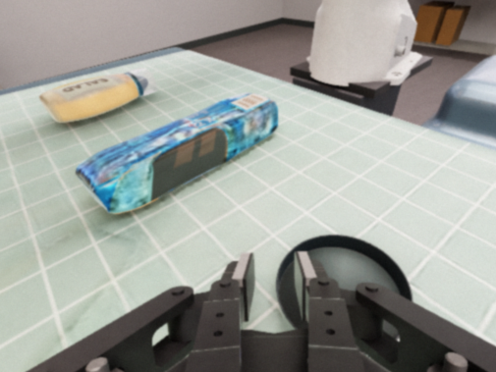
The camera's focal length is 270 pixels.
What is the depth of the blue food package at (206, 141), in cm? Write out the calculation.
Physical size ≈ 20.9 cm
Edges: (88, 192), (277, 112)
Apparent size = √((277 - 88)² + (192 - 112)²) = 205 px
Distance = focal length · physical size / apparent size = 270 · 20.9 / 205 = 27.5 cm
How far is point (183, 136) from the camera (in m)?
0.252
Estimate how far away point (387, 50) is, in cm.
39.2
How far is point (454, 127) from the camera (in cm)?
44.6
